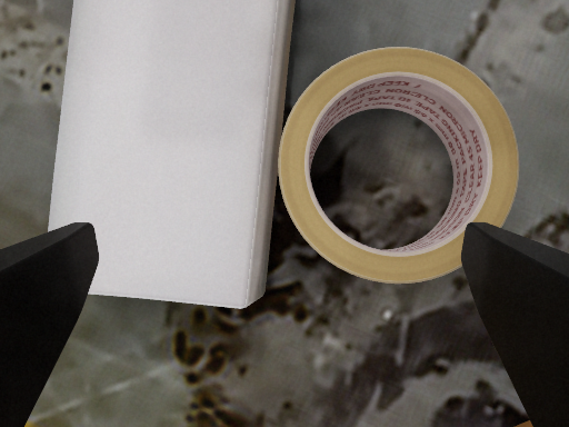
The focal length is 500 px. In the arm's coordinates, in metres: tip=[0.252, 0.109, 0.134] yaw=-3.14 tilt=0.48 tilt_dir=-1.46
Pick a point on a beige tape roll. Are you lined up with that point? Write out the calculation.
Beige tape roll: pixel (478, 164)
Spot straight below the gripper: (297, 242)
Gap right in the picture ≈ 0.079 m
Gap up in the picture ≈ 0.034 m
Picture right, in the arm's axes = (cos(yaw), sin(yaw)) = (cos(-3.14), sin(-3.14)) = (-1.000, -0.002)
Picture up, in the arm's axes = (-sin(yaw), cos(yaw)) = (0.002, -1.000)
Move = gap right × picture right + gap up × picture up = 0.079 × (-1.000, -0.002) + 0.034 × (0.002, -1.000) = (-0.079, -0.034) m
New position = tip + move = (0.252, 0.109) + (-0.079, -0.034) = (0.173, 0.075) m
Distance to move = √((-0.079)² + (-0.034)²) = 0.086 m
Lined up (within 0.02 m)? 0.086 ≥ 0.02, so no
